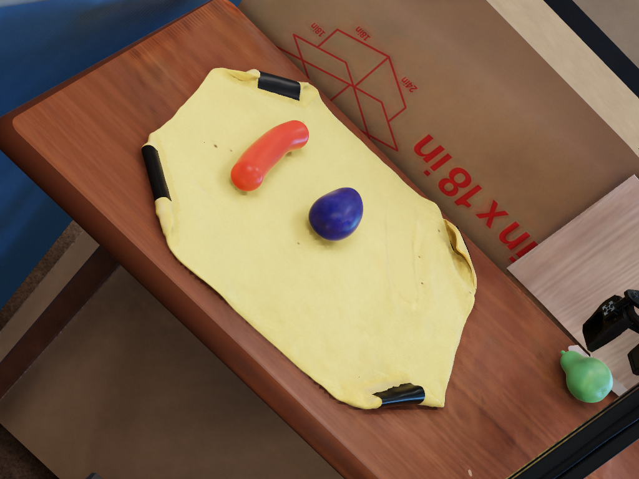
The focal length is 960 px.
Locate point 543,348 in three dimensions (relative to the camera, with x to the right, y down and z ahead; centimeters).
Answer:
(20.9, 10.1, 89.5)

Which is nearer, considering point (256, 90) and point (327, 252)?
point (327, 252)

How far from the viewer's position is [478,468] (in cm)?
73.0

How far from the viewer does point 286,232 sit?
747mm

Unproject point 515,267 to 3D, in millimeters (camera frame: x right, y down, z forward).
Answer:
(190, 27, 929)

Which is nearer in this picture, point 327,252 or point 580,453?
point 580,453

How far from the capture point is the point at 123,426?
124.2 cm

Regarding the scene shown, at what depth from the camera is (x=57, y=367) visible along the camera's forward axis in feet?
4.059

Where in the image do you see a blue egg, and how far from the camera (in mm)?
[341,222], 748 mm

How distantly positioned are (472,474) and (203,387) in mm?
504

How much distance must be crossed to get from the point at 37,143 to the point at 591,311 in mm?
547

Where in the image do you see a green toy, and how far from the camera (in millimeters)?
(592, 383), 851 millimeters

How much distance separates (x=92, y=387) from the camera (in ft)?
4.035

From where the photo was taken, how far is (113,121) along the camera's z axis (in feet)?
2.295

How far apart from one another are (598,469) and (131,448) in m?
0.649

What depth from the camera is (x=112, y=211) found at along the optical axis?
645mm

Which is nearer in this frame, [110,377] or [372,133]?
[372,133]

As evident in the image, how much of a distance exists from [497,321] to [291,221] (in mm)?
232

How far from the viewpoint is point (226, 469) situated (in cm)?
120.7
